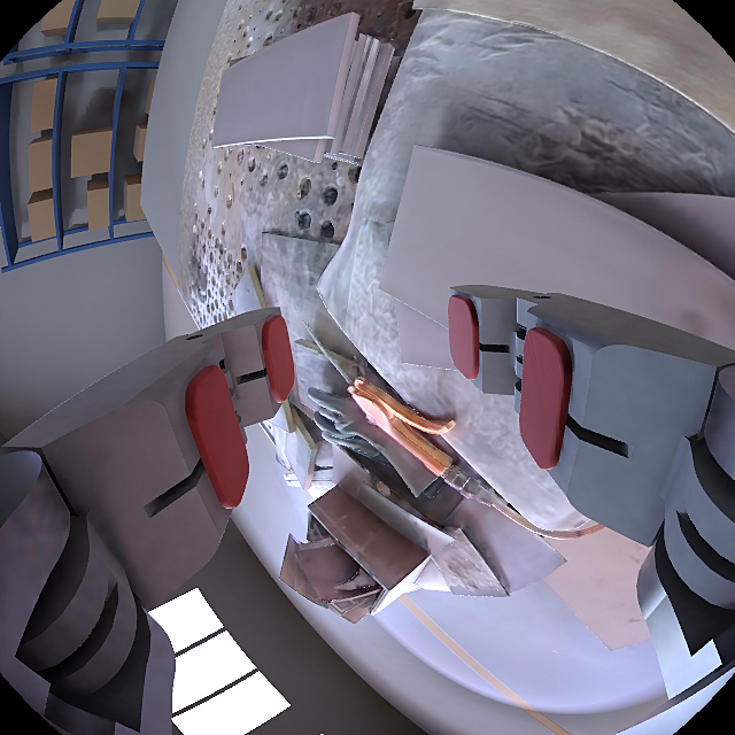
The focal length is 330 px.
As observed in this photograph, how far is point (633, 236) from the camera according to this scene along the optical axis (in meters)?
0.13

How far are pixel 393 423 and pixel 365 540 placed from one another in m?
0.20

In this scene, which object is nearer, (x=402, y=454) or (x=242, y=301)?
(x=402, y=454)

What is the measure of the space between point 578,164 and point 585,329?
0.18 meters

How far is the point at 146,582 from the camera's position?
0.04 metres

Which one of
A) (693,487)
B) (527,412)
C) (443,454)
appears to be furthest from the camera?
(443,454)

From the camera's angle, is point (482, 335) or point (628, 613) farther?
point (628, 613)

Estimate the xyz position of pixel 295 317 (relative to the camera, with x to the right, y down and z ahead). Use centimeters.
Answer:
(-10.7, -7.4, 47.8)

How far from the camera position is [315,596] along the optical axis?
0.42m

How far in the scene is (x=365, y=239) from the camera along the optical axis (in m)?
0.28

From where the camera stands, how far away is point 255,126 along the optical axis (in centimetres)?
27.7

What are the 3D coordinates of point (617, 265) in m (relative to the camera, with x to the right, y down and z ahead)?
(0.138, -0.056, 0.139)

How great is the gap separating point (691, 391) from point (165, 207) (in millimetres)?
1315

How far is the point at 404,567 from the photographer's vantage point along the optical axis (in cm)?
39.2

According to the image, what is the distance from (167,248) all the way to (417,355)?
3.776ft

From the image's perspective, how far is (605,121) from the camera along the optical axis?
0.12 metres

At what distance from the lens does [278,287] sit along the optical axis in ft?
1.60
